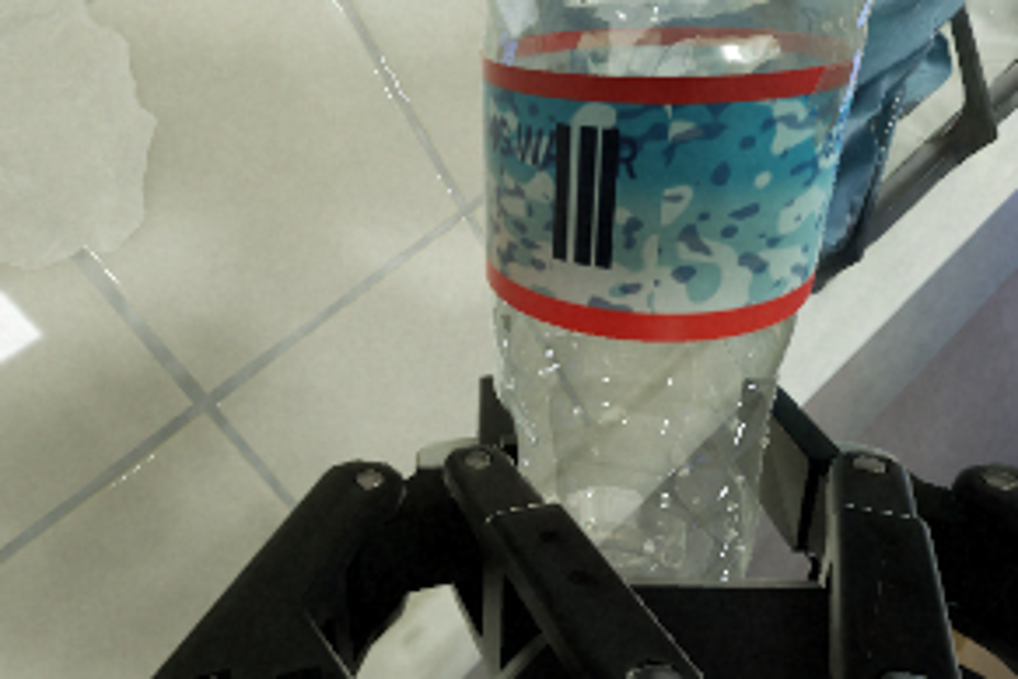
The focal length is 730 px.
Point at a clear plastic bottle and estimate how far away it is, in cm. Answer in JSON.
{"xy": [627, 131], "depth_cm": 10.5}
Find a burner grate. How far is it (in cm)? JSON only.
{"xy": [981, 103], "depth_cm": 36.0}
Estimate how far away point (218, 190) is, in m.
0.23
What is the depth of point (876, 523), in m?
0.10
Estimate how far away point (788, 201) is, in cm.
11.2
